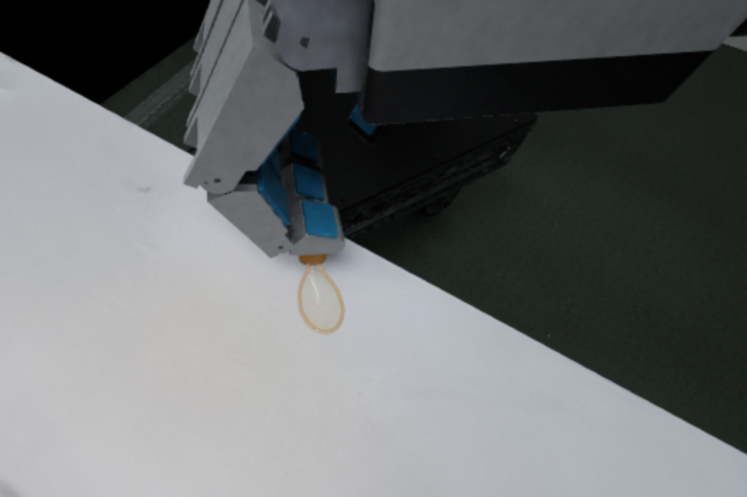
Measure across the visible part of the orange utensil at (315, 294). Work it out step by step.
Actual span ≈ 2.7 cm
Endpoints: (297, 300), (337, 287)
Span in pixels = √((337 - 297)² + (300 - 287)²) = 42 px
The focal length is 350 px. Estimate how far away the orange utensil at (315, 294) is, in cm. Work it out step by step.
Depth = focal length × actual span / span in pixels = 350 × 2.7 / 42 = 22.5 cm
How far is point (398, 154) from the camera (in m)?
0.69
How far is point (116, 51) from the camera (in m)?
1.19
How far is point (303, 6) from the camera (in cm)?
8.9
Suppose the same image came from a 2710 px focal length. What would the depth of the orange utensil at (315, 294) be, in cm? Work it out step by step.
Depth = focal length × actual span / span in pixels = 2710 × 2.7 / 42 = 174.2 cm
